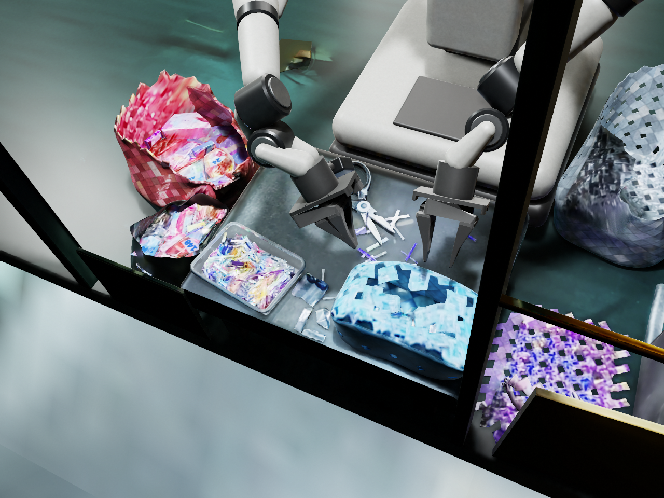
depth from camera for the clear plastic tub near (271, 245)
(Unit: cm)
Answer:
113.2
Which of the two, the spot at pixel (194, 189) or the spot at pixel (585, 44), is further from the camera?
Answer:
spot at pixel (194, 189)
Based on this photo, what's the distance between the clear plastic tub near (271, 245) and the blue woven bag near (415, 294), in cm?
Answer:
26.7
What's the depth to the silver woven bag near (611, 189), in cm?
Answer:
117.7
